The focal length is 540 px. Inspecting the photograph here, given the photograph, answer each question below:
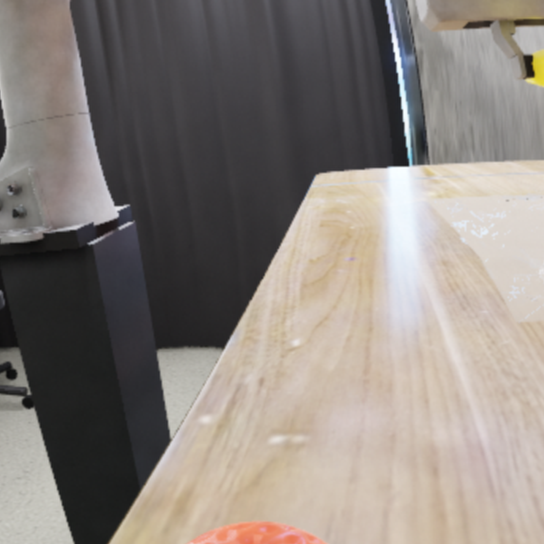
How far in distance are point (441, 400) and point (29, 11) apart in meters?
0.580

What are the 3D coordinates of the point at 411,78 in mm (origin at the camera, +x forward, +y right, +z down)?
(2017, 578, -751)

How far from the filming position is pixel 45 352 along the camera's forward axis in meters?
0.649

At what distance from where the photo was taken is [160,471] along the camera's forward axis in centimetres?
16.5

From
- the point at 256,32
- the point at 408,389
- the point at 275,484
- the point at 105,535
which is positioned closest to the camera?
the point at 275,484

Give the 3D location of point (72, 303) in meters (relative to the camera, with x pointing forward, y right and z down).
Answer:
(0.623, -0.242, 0.039)

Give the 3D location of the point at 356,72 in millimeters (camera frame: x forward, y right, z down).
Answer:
(2072, 364, -792)

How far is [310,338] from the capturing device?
26.7 centimetres

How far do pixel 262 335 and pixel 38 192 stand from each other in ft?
1.395

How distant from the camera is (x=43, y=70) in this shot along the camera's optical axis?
569 millimetres

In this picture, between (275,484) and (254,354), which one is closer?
(275,484)

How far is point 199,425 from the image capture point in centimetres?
19.3

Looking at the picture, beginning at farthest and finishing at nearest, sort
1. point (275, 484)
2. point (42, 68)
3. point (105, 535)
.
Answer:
1. point (105, 535)
2. point (42, 68)
3. point (275, 484)

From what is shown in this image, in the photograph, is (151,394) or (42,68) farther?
(151,394)

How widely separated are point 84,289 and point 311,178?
1693 mm

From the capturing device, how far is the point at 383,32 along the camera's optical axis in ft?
6.498

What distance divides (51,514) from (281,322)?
1.397 meters

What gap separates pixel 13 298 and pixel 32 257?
0.068 meters

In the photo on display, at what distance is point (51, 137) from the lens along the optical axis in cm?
59.1

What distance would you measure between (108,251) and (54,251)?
0.221ft

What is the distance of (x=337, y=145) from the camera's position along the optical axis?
216.1 cm

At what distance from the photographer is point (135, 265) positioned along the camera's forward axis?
2.373ft
